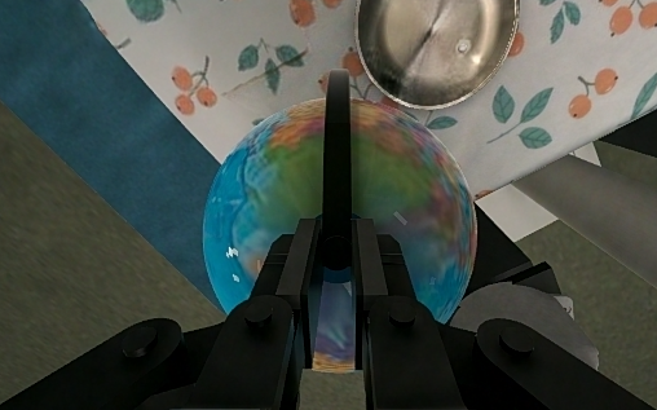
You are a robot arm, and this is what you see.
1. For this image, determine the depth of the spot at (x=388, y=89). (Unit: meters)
0.293m
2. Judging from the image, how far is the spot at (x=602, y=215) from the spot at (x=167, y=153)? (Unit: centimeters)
61.2cm
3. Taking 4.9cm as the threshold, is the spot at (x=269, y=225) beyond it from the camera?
Yep
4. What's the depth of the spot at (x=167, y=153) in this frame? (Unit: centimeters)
34.2cm
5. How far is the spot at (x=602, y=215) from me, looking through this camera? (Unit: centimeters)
46.6cm
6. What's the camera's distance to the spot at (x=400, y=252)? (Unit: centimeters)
8.5cm
